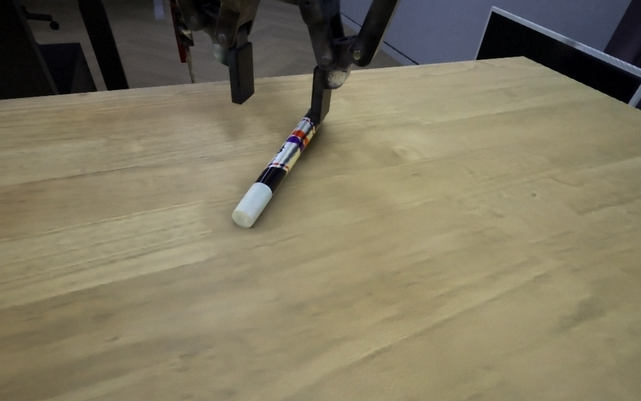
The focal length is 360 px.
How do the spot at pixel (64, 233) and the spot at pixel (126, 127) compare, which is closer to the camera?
The spot at pixel (64, 233).

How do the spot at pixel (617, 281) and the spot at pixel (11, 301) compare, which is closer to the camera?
The spot at pixel (11, 301).

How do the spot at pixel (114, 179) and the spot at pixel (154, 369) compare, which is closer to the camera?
The spot at pixel (154, 369).

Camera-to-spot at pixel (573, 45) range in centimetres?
About 108.8 centimeters.

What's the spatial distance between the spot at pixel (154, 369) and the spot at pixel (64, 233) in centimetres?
About 10.7 centimeters.

